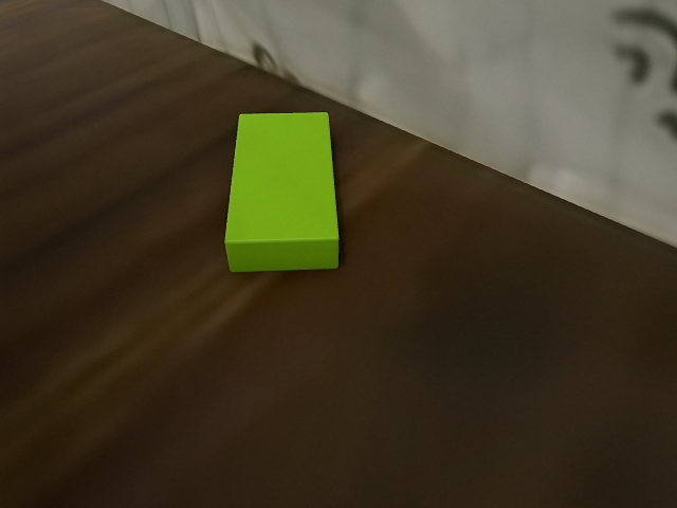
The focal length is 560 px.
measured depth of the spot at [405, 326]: 0.130 m.
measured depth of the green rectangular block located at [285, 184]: 0.148 m.
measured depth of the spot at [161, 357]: 0.124 m.
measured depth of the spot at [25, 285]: 0.138 m.
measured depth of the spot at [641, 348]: 0.127 m.
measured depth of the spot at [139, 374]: 0.121 m.
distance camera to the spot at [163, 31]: 0.235 m.
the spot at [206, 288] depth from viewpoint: 0.138 m.
